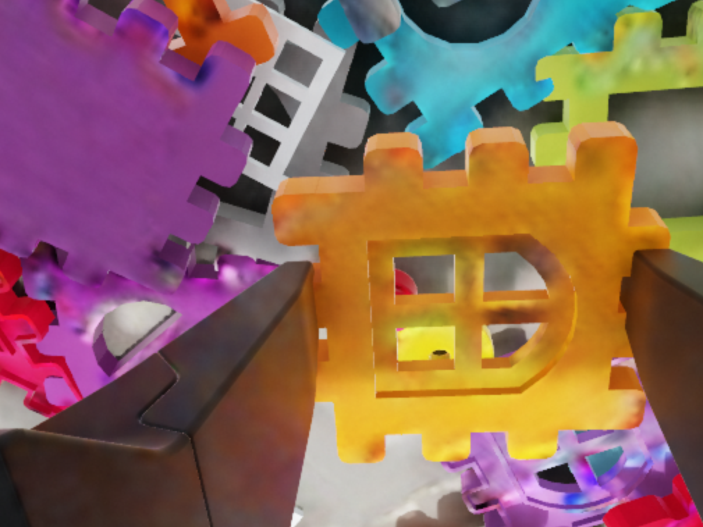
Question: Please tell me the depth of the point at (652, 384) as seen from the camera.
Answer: 3.9 in.

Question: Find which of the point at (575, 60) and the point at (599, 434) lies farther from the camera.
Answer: The point at (599, 434).

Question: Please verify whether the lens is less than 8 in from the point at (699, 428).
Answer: Yep.

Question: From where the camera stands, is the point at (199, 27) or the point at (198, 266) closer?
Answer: The point at (199, 27).

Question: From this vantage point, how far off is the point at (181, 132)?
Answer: 4.9 in.

